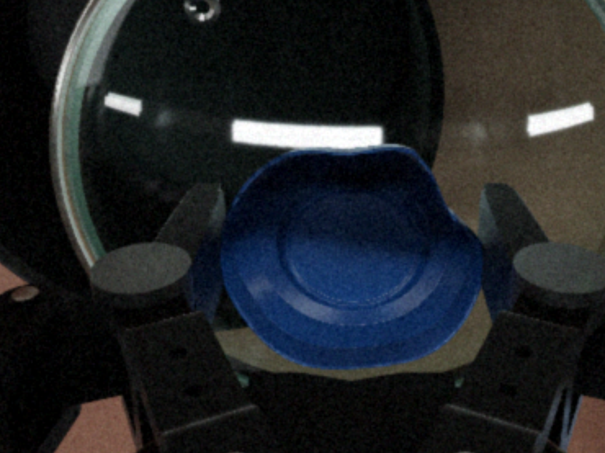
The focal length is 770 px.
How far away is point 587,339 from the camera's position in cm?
13.4

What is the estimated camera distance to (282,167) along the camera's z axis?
0.575 feet

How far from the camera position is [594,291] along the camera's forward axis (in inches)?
5.06

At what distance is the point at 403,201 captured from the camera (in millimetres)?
178

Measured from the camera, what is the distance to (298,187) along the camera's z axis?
18.0 cm

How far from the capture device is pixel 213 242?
0.170m

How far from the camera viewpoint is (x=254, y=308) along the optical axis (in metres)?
0.192
